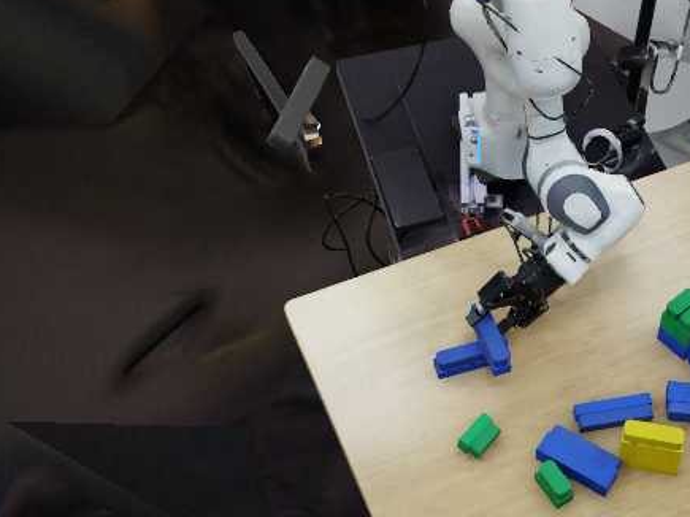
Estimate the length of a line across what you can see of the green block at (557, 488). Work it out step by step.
Actual size ≈ 7.2 cm
Opposite edges: (539, 464), (568, 502)
Size in pixels = √((568 − 539)² + (502 − 464)²) = 48 px
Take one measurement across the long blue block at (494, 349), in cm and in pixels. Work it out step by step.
Actual size ≈ 9.5 cm
Opposite edges: (482, 320), (504, 372)
Size in pixels = √((504 − 482)² + (372 − 320)²) = 56 px
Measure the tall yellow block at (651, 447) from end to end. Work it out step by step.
Actual size ≈ 9.5 cm
Opposite edges: (620, 442), (681, 452)
Size in pixels = √((681 − 620)² + (452 − 442)²) = 62 px
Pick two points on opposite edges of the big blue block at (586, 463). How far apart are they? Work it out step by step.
Actual size ≈ 12.9 cm
Opposite edges: (543, 439), (615, 479)
Size in pixels = √((615 − 543)² + (479 − 439)²) = 82 px
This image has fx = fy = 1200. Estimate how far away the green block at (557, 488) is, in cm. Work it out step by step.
Distance = focal length × actual size / size in pixels = 1200 × 7.2 / 48 = 180.0 cm
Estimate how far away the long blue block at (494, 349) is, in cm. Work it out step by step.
Distance = focal length × actual size / size in pixels = 1200 × 9.5 / 56 = 203.6 cm
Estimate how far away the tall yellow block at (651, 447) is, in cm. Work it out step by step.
Distance = focal length × actual size / size in pixels = 1200 × 9.5 / 62 = 183.9 cm
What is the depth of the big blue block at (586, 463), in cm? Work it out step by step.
Distance = focal length × actual size / size in pixels = 1200 × 12.9 / 82 = 188.8 cm
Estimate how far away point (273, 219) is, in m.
3.252
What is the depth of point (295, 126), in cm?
169.6
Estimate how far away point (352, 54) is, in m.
3.696
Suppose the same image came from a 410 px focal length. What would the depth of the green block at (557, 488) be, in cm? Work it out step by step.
Distance = focal length × actual size / size in pixels = 410 × 7.2 / 48 = 61.5 cm
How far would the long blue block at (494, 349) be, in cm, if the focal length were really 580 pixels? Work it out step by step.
Distance = focal length × actual size / size in pixels = 580 × 9.5 / 56 = 98.4 cm
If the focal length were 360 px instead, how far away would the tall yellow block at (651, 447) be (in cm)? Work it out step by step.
Distance = focal length × actual size / size in pixels = 360 × 9.5 / 62 = 55.2 cm
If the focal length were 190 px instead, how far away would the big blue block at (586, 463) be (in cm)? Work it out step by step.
Distance = focal length × actual size / size in pixels = 190 × 12.9 / 82 = 29.9 cm
